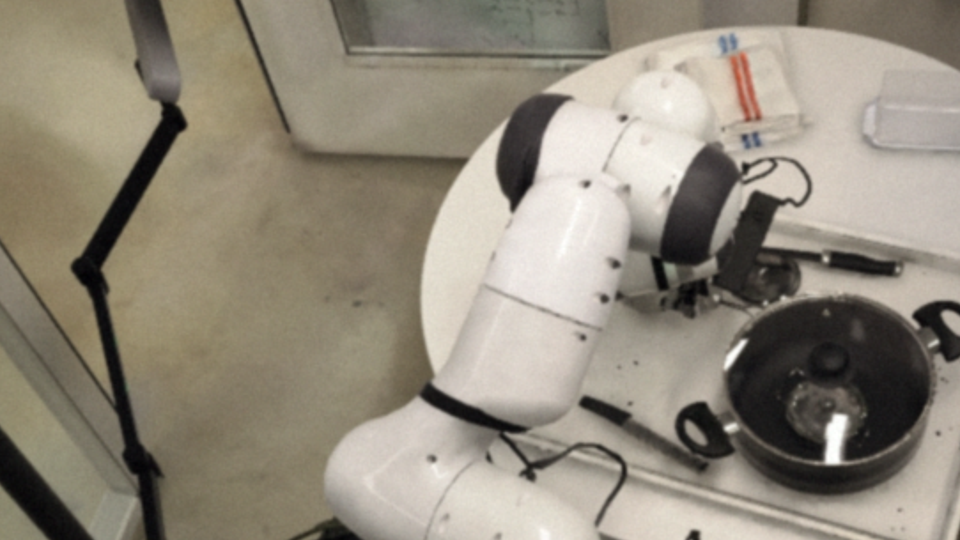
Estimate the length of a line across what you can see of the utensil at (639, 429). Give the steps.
Real span ≈ 19.7 cm
Endpoints: (582, 396), (708, 470)
Apparent span = √((708 - 582)² + (470 - 396)²) = 146 px
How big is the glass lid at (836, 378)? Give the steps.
Real span ≈ 24.7 cm
Endpoints: (722, 378), (936, 378)
Apparent span = 936 - 722 = 214 px
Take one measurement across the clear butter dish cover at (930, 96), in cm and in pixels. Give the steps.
Real span ≈ 10.1 cm
Endpoints: (929, 145), (932, 70)
Apparent span = √((932 - 929)² + (145 - 70)²) = 75 px
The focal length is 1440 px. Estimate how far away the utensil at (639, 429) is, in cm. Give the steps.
Distance from the camera = focal length · real span / apparent span = 1440 · 19.7 / 146 = 194.3 cm
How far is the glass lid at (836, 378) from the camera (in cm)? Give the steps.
Distance from the camera = focal length · real span / apparent span = 1440 · 24.7 / 214 = 166.2 cm
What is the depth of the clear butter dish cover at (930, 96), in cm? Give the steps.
Distance from the camera = focal length · real span / apparent span = 1440 · 10.1 / 75 = 193.9 cm
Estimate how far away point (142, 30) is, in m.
1.53
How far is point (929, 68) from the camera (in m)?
2.09
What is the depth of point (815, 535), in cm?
173.6
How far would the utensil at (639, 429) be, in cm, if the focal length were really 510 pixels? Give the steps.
Distance from the camera = focal length · real span / apparent span = 510 · 19.7 / 146 = 68.8 cm
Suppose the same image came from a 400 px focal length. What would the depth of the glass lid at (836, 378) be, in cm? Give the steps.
Distance from the camera = focal length · real span / apparent span = 400 · 24.7 / 214 = 46.2 cm
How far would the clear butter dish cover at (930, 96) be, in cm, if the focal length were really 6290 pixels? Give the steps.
Distance from the camera = focal length · real span / apparent span = 6290 · 10.1 / 75 = 847.1 cm
